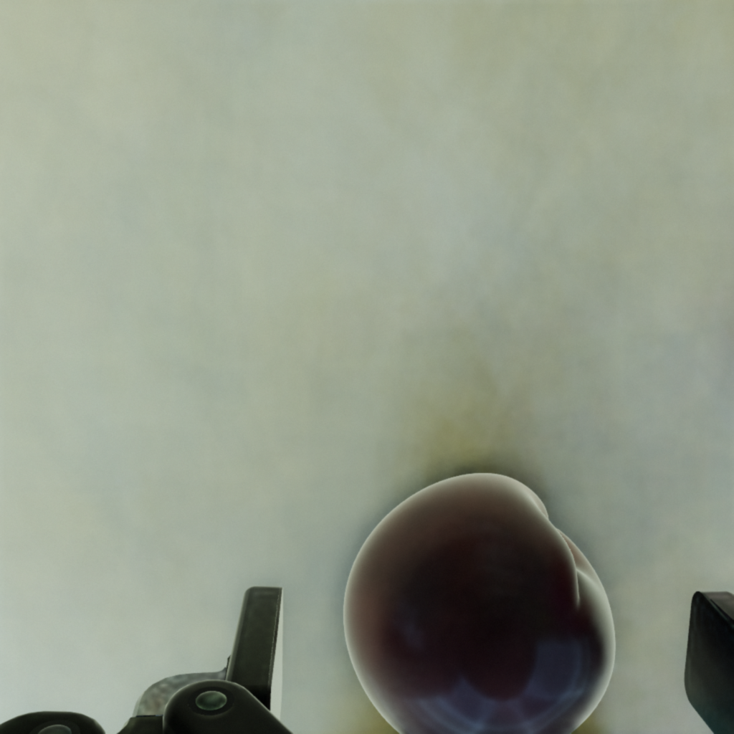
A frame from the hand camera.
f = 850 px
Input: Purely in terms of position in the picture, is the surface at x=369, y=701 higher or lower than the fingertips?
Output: lower
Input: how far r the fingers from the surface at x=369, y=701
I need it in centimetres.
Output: 5.2
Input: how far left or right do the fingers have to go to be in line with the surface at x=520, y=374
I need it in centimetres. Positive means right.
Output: 1.4
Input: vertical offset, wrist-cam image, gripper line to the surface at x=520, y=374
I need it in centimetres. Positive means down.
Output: -4.2
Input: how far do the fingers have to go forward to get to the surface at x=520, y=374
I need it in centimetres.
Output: 3.2
